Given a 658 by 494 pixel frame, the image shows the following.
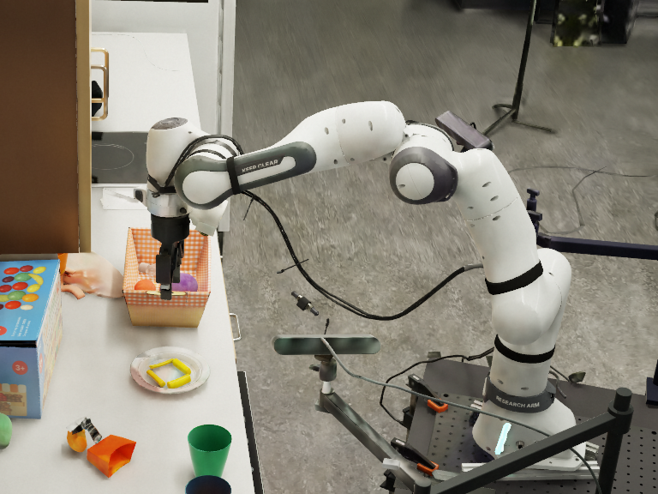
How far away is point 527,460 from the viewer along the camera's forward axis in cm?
217.8

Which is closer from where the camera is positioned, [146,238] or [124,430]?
[124,430]

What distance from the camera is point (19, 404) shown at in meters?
2.58

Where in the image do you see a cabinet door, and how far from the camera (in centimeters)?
[84,230], 215.6 centimeters

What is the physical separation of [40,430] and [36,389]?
7.7 centimetres

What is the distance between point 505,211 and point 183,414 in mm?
727

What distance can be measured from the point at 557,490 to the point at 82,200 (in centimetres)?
112.7

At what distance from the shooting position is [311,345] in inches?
85.62

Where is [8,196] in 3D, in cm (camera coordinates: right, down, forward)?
(-48.8, -7.6, 211.0)

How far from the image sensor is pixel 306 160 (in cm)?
247.6

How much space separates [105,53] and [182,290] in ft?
1.95

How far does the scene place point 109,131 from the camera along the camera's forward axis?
3.65m

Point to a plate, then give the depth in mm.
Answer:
(146, 356), 2777 mm

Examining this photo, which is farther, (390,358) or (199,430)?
(390,358)

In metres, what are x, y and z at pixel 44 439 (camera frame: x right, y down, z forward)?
(-0.523, 0.354, 2.552)

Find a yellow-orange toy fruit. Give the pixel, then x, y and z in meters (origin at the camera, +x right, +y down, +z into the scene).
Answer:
[73, 437], at (-0.462, 0.344, 2.502)

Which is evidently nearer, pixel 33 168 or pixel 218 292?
pixel 33 168

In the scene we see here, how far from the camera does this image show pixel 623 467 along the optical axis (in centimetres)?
275.6

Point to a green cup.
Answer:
(212, 448)

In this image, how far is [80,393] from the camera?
2680mm

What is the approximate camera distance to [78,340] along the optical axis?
2.83 m
